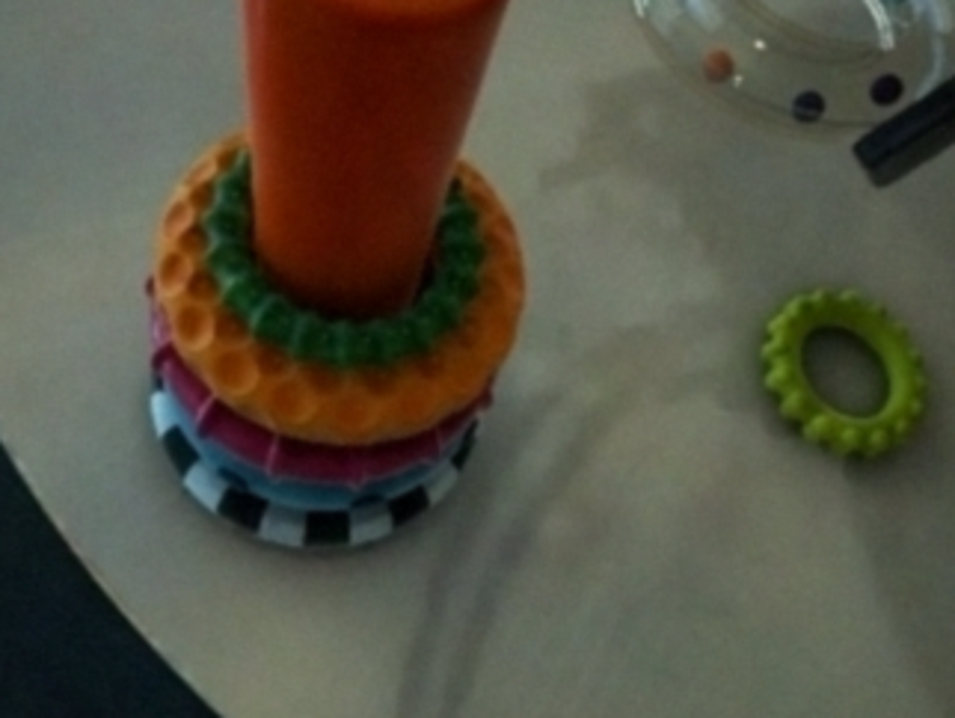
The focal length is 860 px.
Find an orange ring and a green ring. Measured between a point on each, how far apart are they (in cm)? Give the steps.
Orange ring: at (410, 399), depth ≈ 19.4 cm
Green ring: at (846, 431), depth ≈ 32.0 cm
Difference in the image plane ≈ 15.3 cm
Depth difference = 32.0 - 19.4 = 12.6 cm
Distance = sqrt(difference in the image plane^2 + depth difference^2) = sqrt(15.3^2 + 12.6^2) = 19.8 cm
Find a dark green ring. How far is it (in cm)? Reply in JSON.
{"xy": [262, 310], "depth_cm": 18.1}
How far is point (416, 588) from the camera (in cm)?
27.8
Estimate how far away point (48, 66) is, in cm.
31.7
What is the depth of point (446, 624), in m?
0.276
